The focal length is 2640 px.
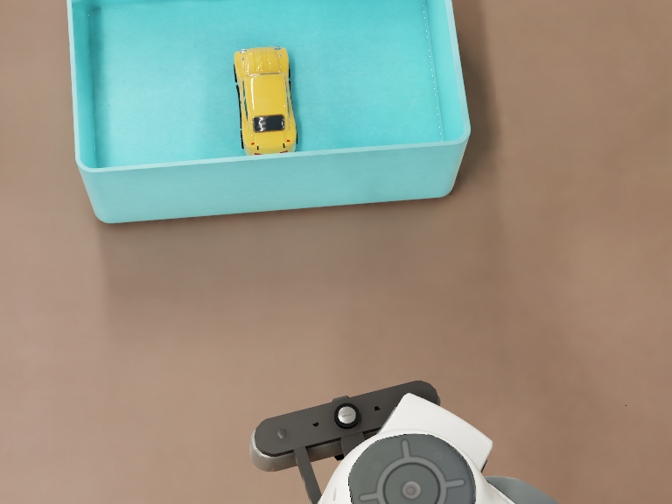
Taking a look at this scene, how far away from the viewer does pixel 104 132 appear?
2255 millimetres

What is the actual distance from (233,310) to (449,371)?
0.610ft

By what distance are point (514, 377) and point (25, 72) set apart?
51.1 cm

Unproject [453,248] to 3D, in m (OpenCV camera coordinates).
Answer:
(0.099, -0.003, 2.209)

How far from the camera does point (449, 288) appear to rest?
218.9 cm

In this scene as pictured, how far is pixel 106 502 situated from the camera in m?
2.087

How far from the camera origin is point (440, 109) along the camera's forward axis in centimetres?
226.8

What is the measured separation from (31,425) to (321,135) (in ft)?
1.179

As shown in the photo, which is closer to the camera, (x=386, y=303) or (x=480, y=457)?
(x=480, y=457)

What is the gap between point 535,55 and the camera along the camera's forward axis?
231.0 cm

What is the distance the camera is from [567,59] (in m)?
2.308

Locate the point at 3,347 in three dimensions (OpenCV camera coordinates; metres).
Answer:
(-0.272, 0.078, 2.157)

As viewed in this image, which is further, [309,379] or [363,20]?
[363,20]

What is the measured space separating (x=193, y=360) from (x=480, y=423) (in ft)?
0.785

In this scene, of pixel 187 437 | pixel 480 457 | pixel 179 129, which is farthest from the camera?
pixel 179 129

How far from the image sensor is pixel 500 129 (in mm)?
2270

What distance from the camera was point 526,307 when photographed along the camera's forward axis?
2.181m

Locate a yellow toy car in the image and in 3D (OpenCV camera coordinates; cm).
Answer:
(271,132), at (-5.4, -10.1, 222.3)
